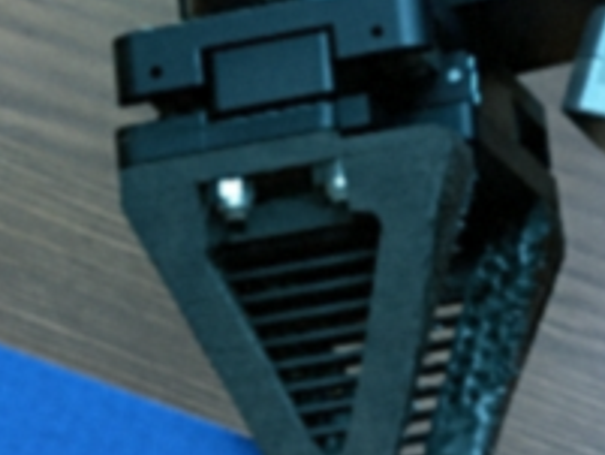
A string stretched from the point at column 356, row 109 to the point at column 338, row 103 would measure 0.4 cm.
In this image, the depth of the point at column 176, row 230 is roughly 104.4 cm.
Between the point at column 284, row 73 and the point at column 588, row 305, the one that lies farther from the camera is the point at column 588, row 305.
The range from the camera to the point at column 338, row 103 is 103.8 cm.
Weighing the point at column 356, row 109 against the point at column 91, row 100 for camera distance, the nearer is the point at column 356, row 109.
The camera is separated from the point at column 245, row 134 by 104.1 cm.
